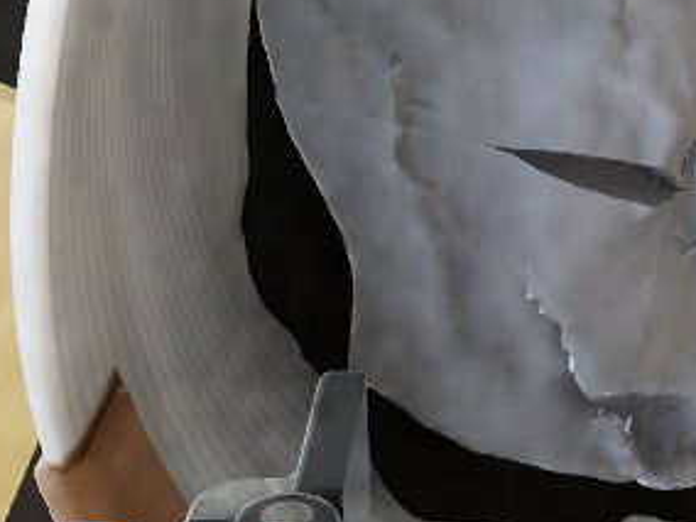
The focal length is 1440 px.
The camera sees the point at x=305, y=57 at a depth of 14.2 inches.
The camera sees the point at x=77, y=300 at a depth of 13.8 inches.
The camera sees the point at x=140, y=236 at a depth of 16.6 inches.
